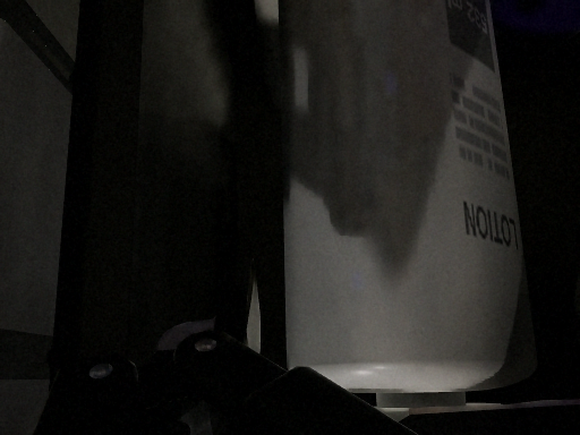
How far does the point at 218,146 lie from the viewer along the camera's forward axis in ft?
0.94

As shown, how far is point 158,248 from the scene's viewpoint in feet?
0.55

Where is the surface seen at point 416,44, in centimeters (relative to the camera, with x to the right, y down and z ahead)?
(3.6, -4.9, 16.4)

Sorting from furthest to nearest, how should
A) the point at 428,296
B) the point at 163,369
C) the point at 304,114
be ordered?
1. the point at 304,114
2. the point at 428,296
3. the point at 163,369

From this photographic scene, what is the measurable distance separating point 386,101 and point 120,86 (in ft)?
0.24

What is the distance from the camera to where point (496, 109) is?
0.616ft

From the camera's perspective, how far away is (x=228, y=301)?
0.13 m

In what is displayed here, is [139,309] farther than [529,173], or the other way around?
[529,173]

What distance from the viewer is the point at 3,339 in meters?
0.12

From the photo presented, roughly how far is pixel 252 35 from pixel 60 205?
0.21 meters

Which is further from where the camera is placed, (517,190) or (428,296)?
(517,190)

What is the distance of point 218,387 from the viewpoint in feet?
0.31

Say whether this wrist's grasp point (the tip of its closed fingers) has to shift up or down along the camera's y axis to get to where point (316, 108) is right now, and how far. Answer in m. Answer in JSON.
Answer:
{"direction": "up", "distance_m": 0.044}

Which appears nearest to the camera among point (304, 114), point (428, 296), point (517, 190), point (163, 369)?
point (163, 369)

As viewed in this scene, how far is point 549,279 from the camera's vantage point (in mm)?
334

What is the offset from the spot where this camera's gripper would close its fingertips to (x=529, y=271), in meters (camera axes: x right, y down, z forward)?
(0.106, 0.019, 0.170)

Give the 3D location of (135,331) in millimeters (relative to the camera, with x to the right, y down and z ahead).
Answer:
(-39, 29, 143)

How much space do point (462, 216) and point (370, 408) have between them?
8.8cm

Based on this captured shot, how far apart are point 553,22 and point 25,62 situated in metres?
0.22

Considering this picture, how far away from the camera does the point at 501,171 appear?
18.0 centimetres

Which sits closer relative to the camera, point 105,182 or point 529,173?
point 105,182

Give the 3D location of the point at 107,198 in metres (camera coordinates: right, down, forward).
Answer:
(-0.047, -0.005, 0.147)

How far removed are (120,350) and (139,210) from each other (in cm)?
3.7

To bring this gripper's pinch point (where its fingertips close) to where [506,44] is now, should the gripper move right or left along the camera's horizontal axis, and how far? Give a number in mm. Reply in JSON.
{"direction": "right", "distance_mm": 72}

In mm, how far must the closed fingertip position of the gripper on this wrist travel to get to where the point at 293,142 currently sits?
48

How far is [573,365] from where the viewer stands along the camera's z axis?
32.0 centimetres

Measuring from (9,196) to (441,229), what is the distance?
10.4cm
